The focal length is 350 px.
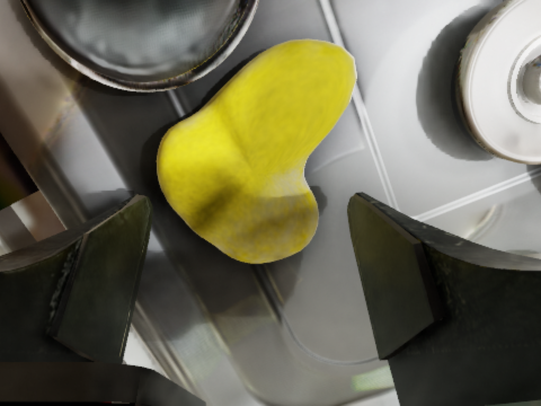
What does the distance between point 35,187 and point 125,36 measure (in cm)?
10.0

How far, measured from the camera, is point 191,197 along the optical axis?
143 mm

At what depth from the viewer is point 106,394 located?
29mm

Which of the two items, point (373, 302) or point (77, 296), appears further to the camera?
point (373, 302)

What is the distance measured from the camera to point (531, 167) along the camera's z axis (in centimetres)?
17.6

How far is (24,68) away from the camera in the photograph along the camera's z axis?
136mm

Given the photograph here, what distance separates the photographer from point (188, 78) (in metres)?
0.13

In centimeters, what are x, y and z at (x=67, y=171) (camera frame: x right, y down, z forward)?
(-9.1, -1.4, 14.7)

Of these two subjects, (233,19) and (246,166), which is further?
(246,166)

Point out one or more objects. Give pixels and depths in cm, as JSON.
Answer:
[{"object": "yellow sponge", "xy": [259, 165], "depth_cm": 14.7}]

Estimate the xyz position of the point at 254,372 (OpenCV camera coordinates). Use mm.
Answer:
(-10, 98, 200)

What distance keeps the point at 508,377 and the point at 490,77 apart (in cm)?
11.9

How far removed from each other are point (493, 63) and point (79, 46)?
0.15 meters

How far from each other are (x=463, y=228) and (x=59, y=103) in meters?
0.20

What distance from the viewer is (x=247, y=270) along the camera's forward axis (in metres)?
0.18

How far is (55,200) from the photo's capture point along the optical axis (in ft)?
0.49

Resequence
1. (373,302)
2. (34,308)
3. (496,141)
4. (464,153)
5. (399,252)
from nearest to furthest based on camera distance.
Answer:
(34,308) → (399,252) → (373,302) → (496,141) → (464,153)

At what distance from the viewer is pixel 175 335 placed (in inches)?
7.08
